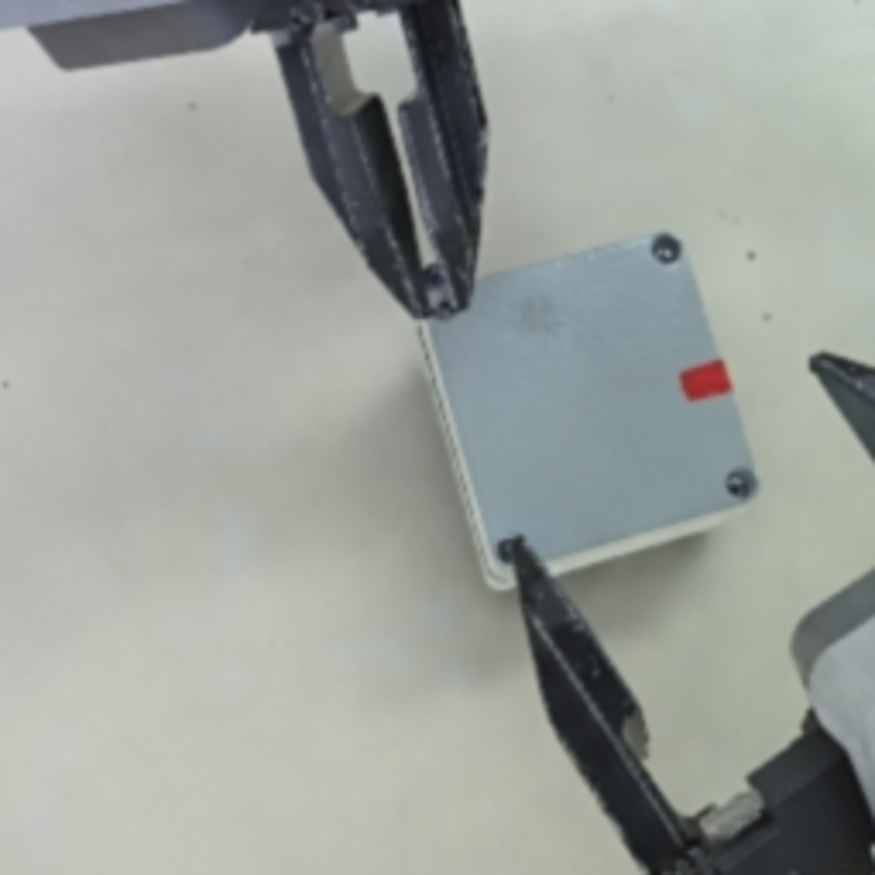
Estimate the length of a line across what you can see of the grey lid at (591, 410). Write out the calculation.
Physical span ≈ 8.0 cm
Edge pixels: (549, 261), (630, 545)
Span in the image = √((630 - 549)² + (545 - 261)²) = 295 px
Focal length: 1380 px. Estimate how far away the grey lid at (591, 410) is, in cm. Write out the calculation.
Distance from the camera = focal length × physical span / span in the image = 1380 × 8.0 / 295 = 37.4 cm
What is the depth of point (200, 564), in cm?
40.2
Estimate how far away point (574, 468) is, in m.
0.361
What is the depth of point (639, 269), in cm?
37.6
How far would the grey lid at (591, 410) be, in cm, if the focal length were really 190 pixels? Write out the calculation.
Distance from the camera = focal length × physical span / span in the image = 190 × 8.0 / 295 = 5.2 cm
